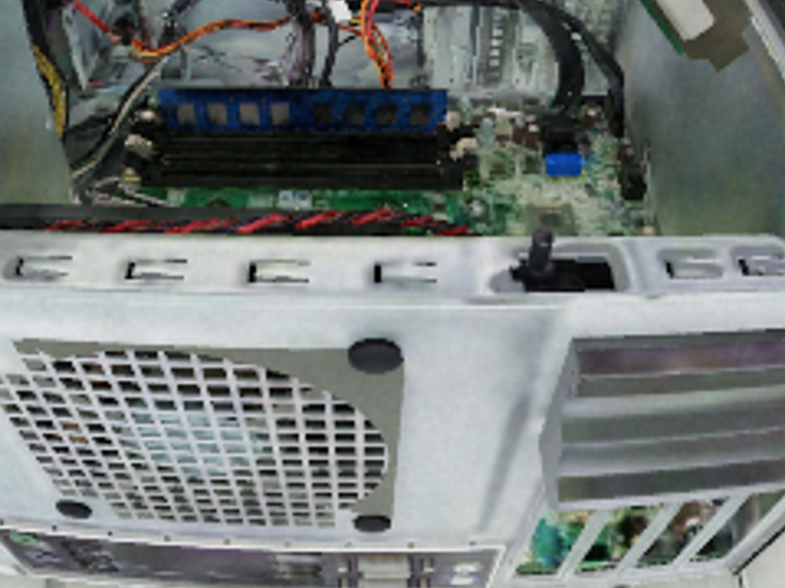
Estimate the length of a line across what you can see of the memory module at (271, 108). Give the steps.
Actual size ≈ 13.3 cm
Endpoints: (160, 108), (446, 108)
Size in pixels = 446 - 160 = 286 px
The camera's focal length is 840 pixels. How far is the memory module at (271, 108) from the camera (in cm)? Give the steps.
Depth = focal length * actual size / size in pixels = 840 * 13.3 / 286 = 39.1 cm
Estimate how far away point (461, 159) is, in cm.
37.0
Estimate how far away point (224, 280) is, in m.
0.142
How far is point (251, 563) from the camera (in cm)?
23.5
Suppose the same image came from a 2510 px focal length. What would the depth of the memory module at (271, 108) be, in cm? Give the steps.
Depth = focal length * actual size / size in pixels = 2510 * 13.3 / 286 = 116.7 cm
